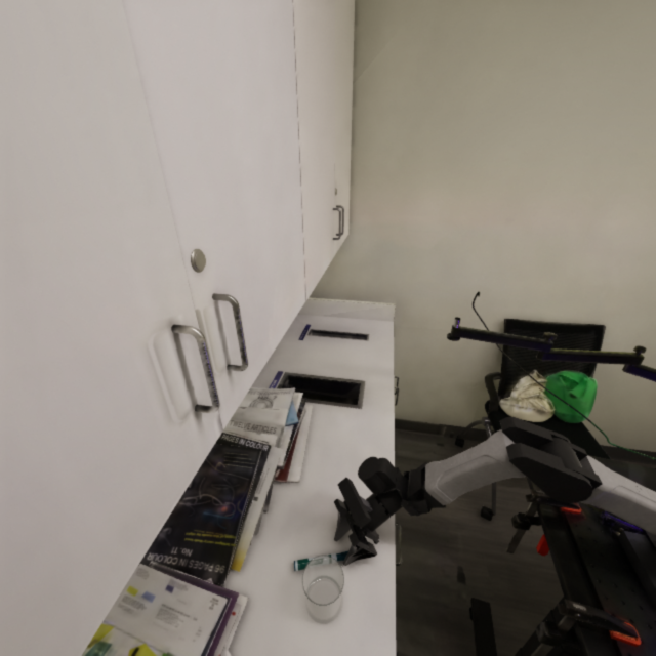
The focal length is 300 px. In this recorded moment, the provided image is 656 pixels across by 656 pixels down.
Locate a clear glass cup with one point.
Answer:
(318, 578)

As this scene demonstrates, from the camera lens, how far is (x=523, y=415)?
1.524 metres

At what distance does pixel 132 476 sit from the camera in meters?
0.254

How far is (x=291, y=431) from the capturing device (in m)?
0.955

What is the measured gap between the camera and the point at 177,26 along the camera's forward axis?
264mm

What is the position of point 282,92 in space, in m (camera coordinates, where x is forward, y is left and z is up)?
(0.512, 0.077, 0.398)

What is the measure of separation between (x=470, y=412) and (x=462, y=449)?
255 millimetres

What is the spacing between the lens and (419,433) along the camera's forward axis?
210.7 cm

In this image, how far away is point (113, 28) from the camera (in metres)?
0.204

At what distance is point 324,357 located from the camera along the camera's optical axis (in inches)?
55.69

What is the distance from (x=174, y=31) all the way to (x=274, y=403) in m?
0.936

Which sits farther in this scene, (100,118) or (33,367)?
(100,118)

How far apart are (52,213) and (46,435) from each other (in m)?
0.132

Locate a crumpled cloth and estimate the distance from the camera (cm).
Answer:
(529,403), 150.3 cm

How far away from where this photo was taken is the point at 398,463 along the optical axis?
1.894 m

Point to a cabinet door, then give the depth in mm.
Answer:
(312, 123), 705 mm

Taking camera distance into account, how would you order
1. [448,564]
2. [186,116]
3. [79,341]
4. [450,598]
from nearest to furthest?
[79,341] → [186,116] → [450,598] → [448,564]

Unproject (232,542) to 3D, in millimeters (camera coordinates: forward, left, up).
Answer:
(696, 220, -493)

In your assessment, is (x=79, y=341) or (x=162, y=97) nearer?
(x=79, y=341)

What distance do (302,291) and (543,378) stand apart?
1.455 meters
